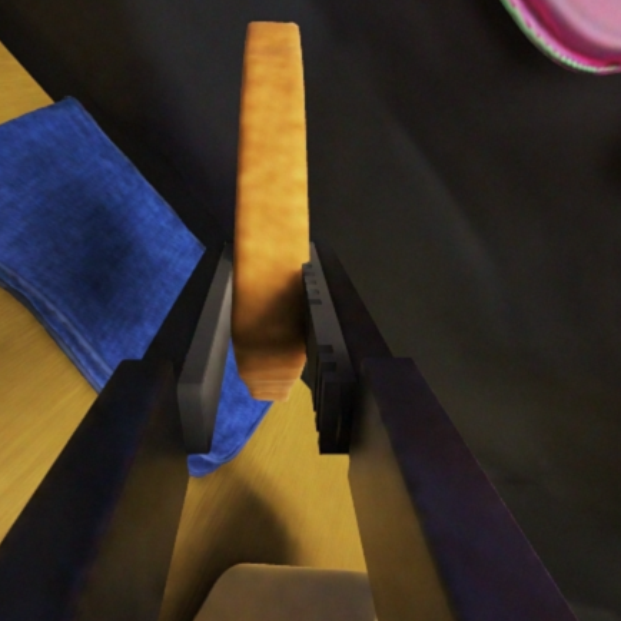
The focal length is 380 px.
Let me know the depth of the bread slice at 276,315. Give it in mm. 75
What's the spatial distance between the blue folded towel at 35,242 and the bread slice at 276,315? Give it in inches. 11.6
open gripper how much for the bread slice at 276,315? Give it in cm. 1.6
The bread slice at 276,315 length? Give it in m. 0.118
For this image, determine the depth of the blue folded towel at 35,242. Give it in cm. 30.1
